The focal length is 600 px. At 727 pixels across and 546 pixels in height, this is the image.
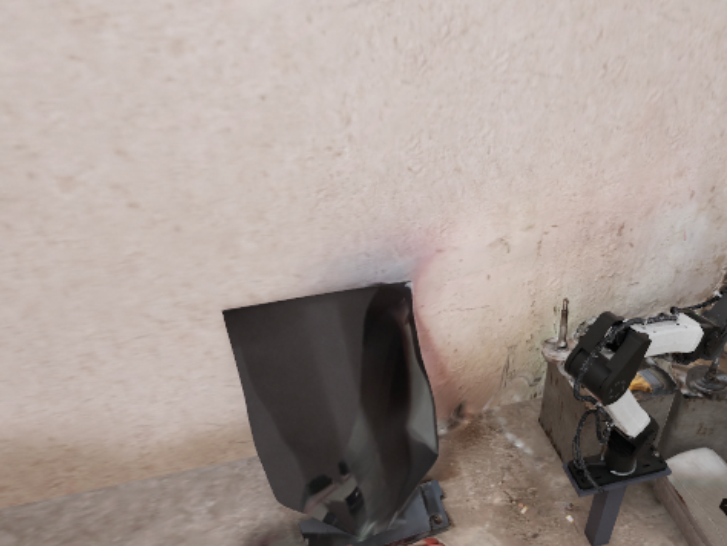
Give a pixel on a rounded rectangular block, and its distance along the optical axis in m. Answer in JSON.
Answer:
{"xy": [703, 514], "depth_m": 1.208}

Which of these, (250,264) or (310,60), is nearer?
(310,60)

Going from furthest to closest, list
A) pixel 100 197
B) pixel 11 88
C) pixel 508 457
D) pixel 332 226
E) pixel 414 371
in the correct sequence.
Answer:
pixel 508 457 → pixel 414 371 → pixel 332 226 → pixel 100 197 → pixel 11 88

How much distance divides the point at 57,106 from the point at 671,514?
1514 mm

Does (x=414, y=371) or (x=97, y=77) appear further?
(x=414, y=371)

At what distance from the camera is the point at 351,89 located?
115.7 cm

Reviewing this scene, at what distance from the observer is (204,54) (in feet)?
3.58

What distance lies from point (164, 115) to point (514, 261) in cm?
80.4

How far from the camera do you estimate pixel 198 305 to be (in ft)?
4.41

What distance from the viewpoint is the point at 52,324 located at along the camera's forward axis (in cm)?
130.8

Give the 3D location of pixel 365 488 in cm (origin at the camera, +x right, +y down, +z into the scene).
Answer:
(0.7, 48.9, 132.4)

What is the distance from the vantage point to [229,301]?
4.427 feet

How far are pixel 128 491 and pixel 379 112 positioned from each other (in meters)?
1.12

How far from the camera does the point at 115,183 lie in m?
1.18

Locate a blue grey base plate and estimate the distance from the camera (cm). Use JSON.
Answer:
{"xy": [425, 516], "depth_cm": 137.4}

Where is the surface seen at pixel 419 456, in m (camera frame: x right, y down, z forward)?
(0.136, 0.440, 1.393)

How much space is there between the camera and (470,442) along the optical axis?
158.0 cm

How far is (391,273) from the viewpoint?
138.4 cm

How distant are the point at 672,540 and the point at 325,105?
4.009ft
